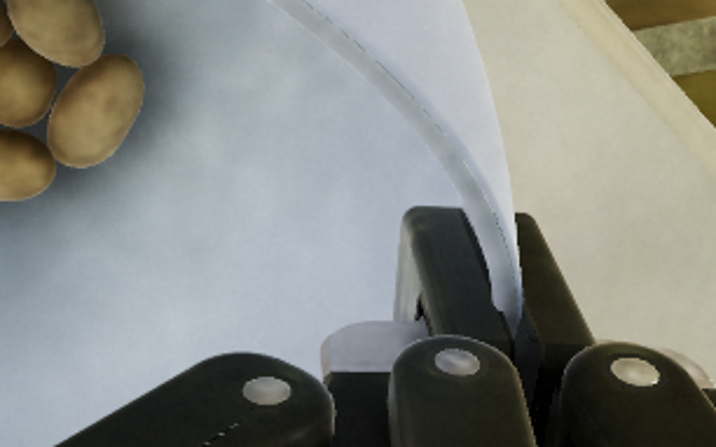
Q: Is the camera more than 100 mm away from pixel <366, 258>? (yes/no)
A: yes
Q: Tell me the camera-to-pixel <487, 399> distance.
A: Looking through the camera, pixel <487, 399> is about 121 mm away.
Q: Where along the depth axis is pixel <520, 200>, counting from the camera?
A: The camera is separated from pixel <520, 200> by 380 mm.
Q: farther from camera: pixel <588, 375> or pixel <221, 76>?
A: Ranking pixel <588, 375> and pixel <221, 76> by depth, the farther comes out as pixel <221, 76>.
